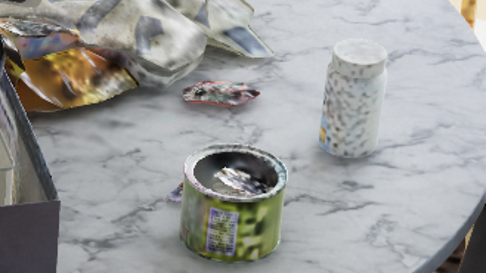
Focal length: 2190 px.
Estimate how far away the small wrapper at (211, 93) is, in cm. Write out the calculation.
Actual size ≈ 7.0 cm
Edge pixels: (183, 93), (259, 93)
Size in pixels = 259 − 183 = 76 px
Distance from the camera = focal length × actual size ÷ size in pixels = 2190 × 7.0 ÷ 76 = 201.7 cm
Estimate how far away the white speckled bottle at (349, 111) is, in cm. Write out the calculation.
Actual size ≈ 5.1 cm
Edge pixels: (322, 108), (381, 115)
Size in pixels = √((381 − 322)² + (115 − 108)²) = 59 px
Distance from the camera = focal length × actual size ÷ size in pixels = 2190 × 5.1 ÷ 59 = 189.3 cm
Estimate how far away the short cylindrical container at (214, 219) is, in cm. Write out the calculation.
Actual size ≈ 8.2 cm
Edge pixels: (182, 199), (283, 207)
Size in pixels = √((283 − 182)² + (207 − 199)²) = 101 px
Distance from the camera = focal length × actual size ÷ size in pixels = 2190 × 8.2 ÷ 101 = 177.8 cm
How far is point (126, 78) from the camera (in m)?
1.99
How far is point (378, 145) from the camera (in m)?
1.94
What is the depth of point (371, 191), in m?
1.88
